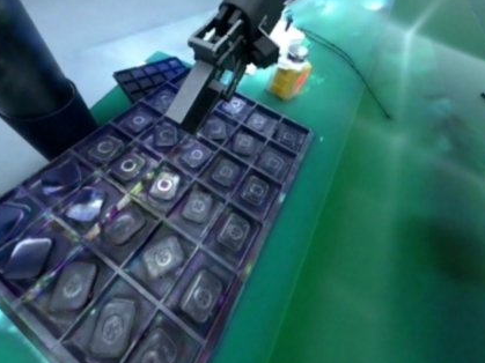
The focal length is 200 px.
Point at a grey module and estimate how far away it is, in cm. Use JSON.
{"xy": [85, 210], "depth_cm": 27.5}
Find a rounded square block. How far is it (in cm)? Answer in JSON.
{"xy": [200, 294], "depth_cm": 24.1}
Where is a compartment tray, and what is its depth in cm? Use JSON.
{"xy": [60, 349], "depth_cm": 19.8}
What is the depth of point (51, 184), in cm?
28.9
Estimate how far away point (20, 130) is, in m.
0.491
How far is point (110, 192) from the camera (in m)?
0.306
